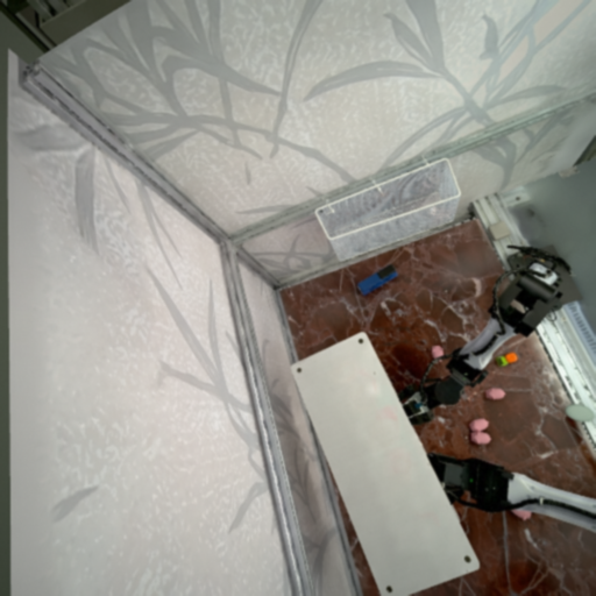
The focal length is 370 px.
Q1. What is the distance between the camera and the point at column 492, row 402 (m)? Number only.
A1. 1.062

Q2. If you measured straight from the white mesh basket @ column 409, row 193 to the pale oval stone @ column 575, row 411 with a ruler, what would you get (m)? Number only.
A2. 0.733

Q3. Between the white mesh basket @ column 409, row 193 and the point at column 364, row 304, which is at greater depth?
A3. point at column 364, row 304

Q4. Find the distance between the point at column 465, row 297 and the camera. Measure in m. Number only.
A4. 1.159

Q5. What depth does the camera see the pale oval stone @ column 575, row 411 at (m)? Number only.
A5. 0.991

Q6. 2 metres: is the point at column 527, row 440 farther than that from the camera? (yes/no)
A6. No

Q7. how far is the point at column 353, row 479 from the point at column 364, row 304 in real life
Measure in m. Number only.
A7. 0.588

